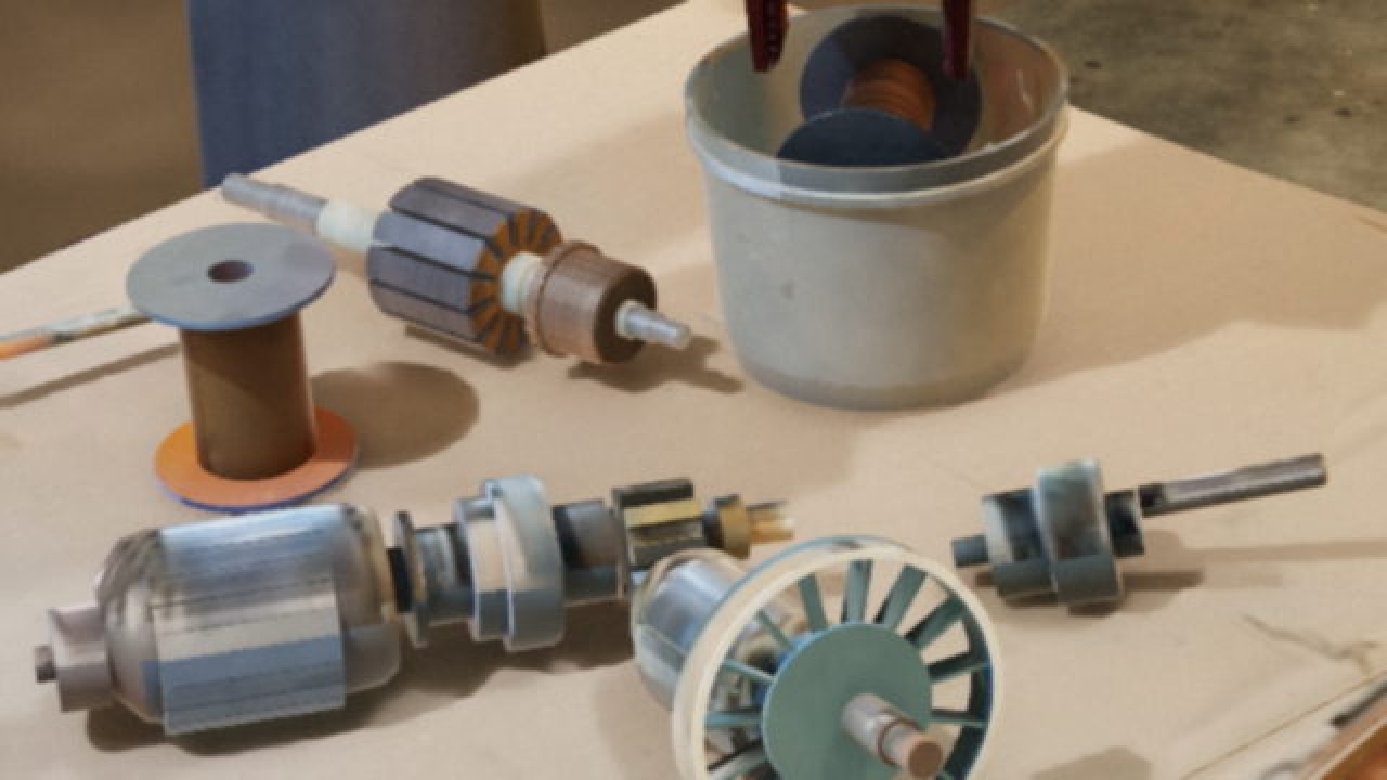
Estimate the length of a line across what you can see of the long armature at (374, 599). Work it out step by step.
True size ≈ 20.1 cm
Edges: (32, 649), (792, 539)
Size in pixels = √((792 − 32)² + (649 − 539)²) = 768 px
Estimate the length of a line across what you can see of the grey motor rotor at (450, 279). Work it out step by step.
True size ≈ 4.6 cm
Edges: (432, 333), (480, 191)
Size in pixels = √((480 − 432)² + (333 − 191)²) = 150 px
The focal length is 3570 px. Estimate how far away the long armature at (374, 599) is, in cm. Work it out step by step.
Distance = focal length × true size / size in pixels = 3570 × 20.1 / 768 = 93.4 cm
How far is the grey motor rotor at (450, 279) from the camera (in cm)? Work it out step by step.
Distance = focal length × true size / size in pixels = 3570 × 4.6 / 150 = 109.5 cm
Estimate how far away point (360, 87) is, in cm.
160.2
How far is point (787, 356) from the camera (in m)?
1.045
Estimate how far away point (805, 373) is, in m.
1.045
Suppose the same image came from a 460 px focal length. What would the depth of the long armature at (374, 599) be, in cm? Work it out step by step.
Distance = focal length × true size / size in pixels = 460 × 20.1 / 768 = 12.0 cm
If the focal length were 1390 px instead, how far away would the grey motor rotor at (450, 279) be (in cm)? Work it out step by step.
Distance = focal length × true size / size in pixels = 1390 × 4.6 / 150 = 42.6 cm
